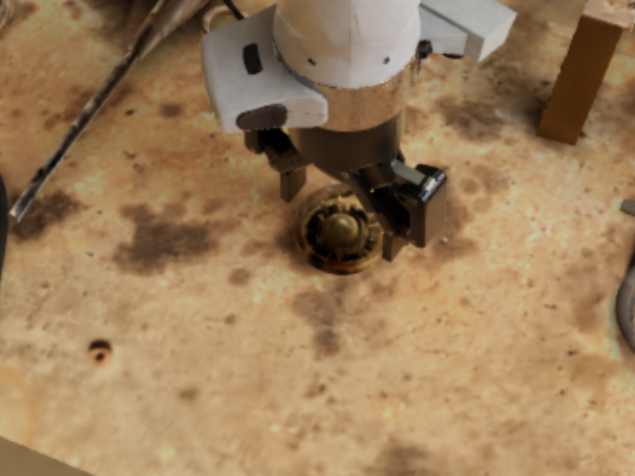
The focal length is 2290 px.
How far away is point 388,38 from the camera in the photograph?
131.4cm

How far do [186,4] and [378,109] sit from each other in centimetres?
30.8

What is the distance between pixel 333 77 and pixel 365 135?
75 millimetres

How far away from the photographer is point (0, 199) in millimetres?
1565

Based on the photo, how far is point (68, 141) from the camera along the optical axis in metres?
1.565

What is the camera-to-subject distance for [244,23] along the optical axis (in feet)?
4.543

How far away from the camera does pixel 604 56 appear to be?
149.0 centimetres

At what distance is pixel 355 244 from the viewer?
1.543m

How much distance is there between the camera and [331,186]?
1.565 metres

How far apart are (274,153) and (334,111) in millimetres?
164

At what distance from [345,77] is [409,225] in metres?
0.179

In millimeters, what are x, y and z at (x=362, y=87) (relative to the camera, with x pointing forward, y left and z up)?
(1340, -26, 88)

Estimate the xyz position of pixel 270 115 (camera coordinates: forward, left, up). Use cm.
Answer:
(136.7, 2.8, 7.3)

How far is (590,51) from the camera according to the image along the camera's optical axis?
4.887 ft

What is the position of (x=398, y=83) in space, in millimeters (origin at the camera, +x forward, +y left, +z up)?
(1357, -48, 91)

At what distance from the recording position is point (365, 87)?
134.1cm
